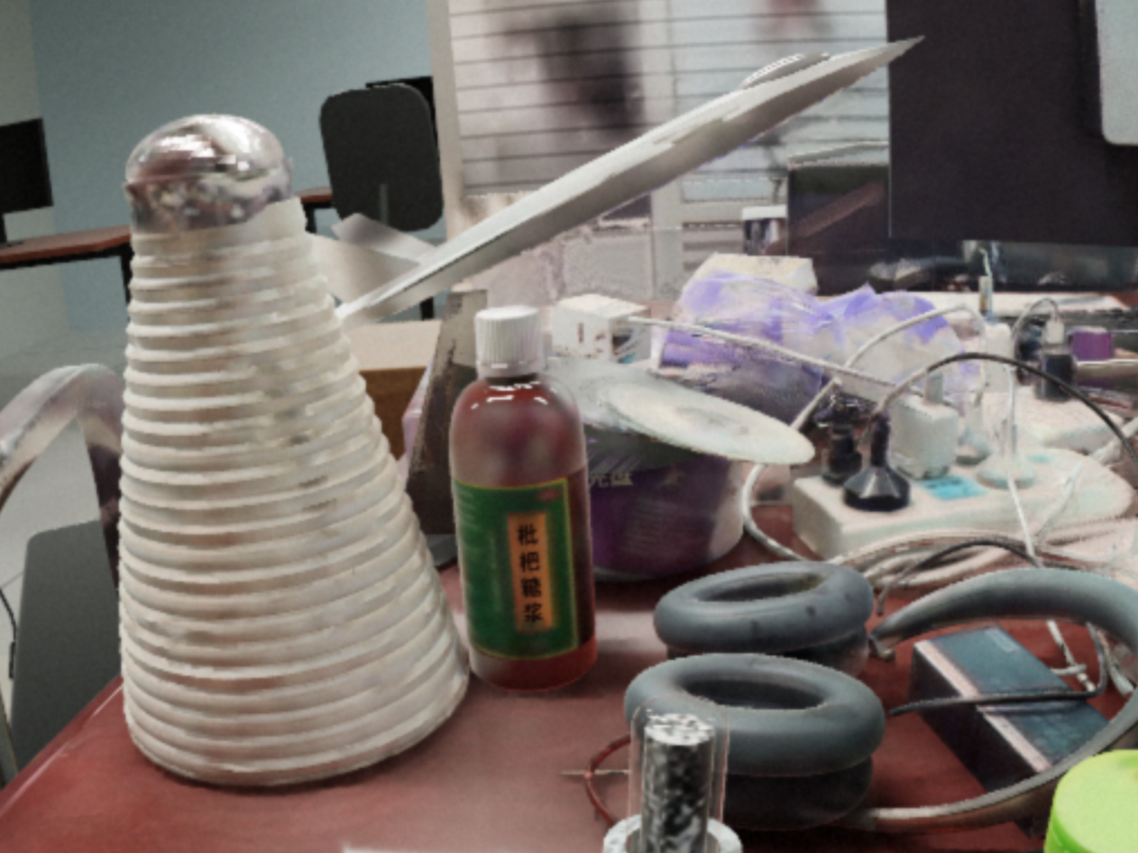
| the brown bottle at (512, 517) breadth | 6 cm |
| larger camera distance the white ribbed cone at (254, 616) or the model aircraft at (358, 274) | the model aircraft |
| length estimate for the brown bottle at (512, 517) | 14 cm |
